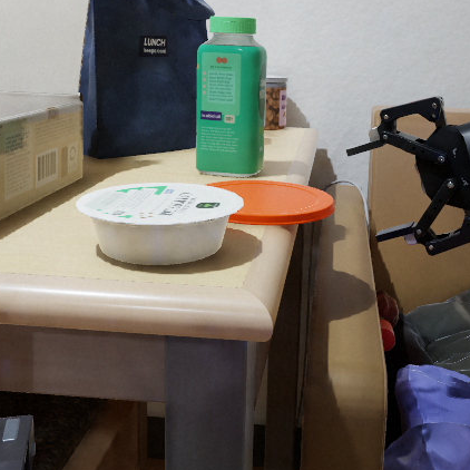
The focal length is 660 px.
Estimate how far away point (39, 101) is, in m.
0.797
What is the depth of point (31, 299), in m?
0.468
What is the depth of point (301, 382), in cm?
146.7
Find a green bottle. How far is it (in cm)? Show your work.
Location: (233, 137)
Endpoints: (230, 177), (232, 33)
Size in pixels = sqrt((232 - 230)^2 + (177 - 33)^2) = 144 px
Physical size: about 17.9 cm
Depth = focal length * physical size / size in pixels = 660 * 17.9 / 144 = 82.0 cm
